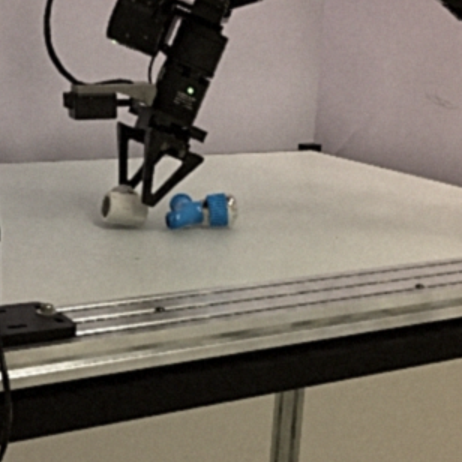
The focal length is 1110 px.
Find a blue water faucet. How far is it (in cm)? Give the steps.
Position in the image: (177, 218)
Edge pixels: (168, 211), (236, 209)
Apparent size = sqrt((236 - 168)^2 + (211 - 209)^2) = 68 px
Real size ≈ 7.9 cm
Distance = focal length * real size / apparent size = 1110 * 7.9 / 68 = 129.0 cm
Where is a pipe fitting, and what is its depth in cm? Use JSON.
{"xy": [120, 201], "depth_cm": 122.7}
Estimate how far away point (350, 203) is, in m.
1.467
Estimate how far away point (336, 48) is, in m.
1.873
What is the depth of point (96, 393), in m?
0.843
